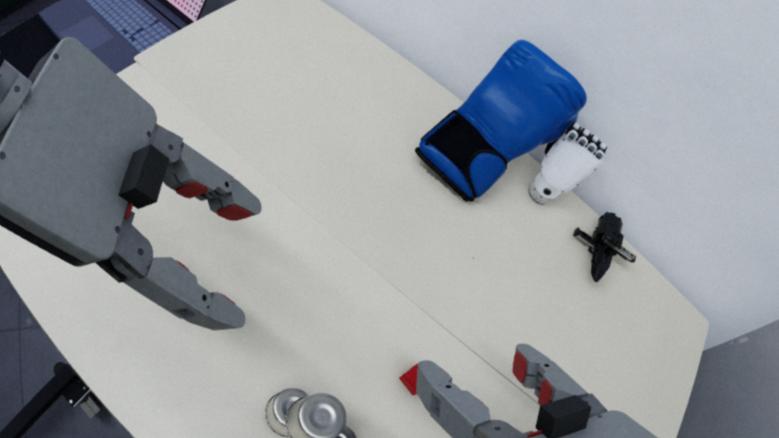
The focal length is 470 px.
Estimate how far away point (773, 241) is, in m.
0.65
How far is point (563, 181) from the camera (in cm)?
76.4
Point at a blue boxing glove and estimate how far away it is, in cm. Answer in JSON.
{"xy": [538, 104], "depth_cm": 69.4}
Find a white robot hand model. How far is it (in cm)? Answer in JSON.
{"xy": [563, 168], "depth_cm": 75.4}
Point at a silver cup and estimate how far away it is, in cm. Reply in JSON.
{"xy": [305, 421], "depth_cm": 40.5}
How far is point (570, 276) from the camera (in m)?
0.78
